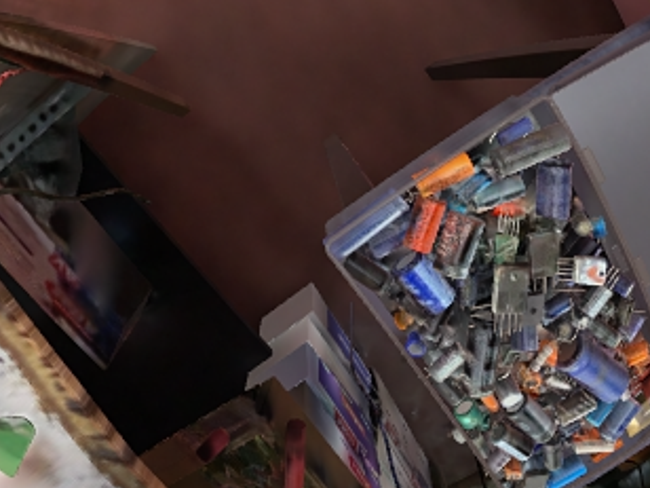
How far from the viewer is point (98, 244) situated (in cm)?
71.3

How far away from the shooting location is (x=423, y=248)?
0.25m

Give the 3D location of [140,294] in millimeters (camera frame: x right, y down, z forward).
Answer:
(-242, 61, 729)

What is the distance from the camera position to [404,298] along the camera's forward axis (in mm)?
262

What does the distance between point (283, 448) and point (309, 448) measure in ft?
0.09

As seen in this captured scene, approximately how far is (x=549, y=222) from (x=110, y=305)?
52.7cm

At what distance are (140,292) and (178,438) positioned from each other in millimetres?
354

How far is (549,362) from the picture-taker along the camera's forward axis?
26.7 cm

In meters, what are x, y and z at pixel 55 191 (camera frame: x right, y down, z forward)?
(-0.347, -0.082, 0.700)

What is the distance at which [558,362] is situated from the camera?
271mm

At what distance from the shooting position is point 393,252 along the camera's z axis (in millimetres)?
271

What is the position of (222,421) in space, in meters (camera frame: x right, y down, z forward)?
(-0.074, 0.126, 0.395)

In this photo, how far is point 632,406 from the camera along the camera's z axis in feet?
0.90

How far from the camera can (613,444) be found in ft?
0.91

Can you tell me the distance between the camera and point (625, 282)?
26.0cm
